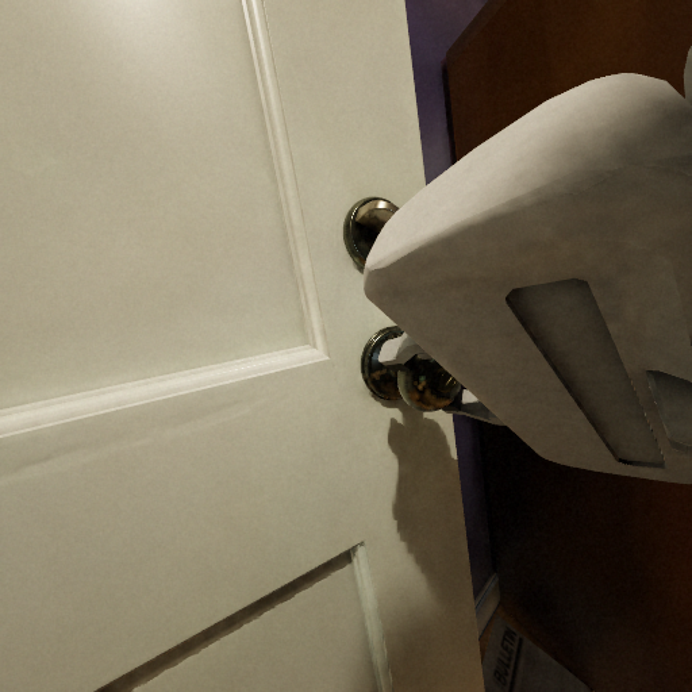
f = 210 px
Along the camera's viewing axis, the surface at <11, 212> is 12 cm out.
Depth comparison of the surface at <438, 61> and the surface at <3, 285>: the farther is the surface at <438, 61>.
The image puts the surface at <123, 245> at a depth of 14 cm.
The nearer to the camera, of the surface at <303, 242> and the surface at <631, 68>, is the surface at <303, 242>.
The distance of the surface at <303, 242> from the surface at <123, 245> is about 12 cm.
